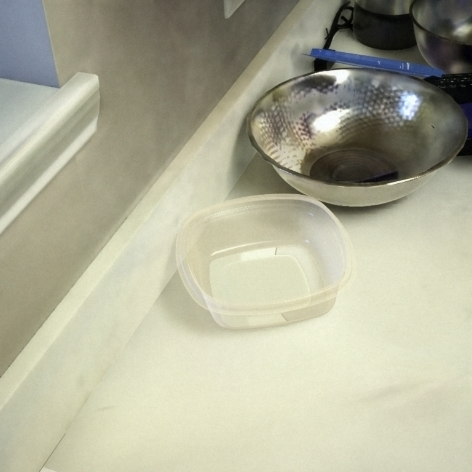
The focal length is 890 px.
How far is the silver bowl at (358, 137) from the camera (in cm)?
104.2
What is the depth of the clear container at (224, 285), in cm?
93.6
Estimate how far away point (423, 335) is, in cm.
90.6
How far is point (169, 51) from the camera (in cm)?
92.2
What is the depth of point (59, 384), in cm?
80.2
